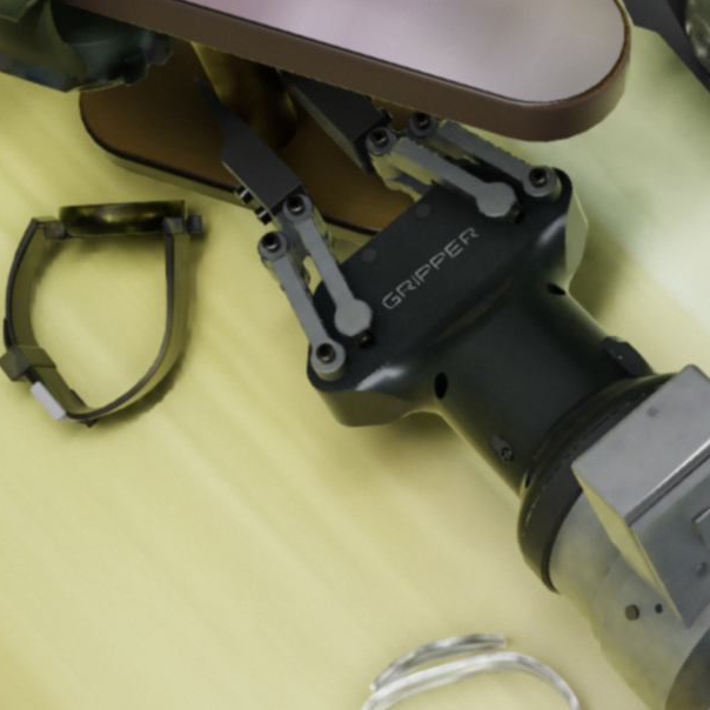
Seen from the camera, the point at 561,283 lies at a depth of 75.3 cm.
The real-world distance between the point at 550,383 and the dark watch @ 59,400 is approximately 17.5 cm.
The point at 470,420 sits 73.5 cm from the camera.
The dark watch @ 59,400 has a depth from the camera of 82.4 cm.
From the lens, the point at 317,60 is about 69.9 cm away.
